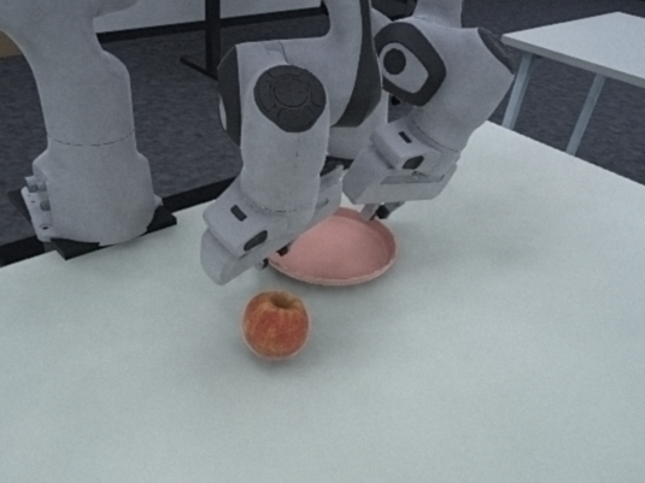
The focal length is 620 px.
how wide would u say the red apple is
7.6cm
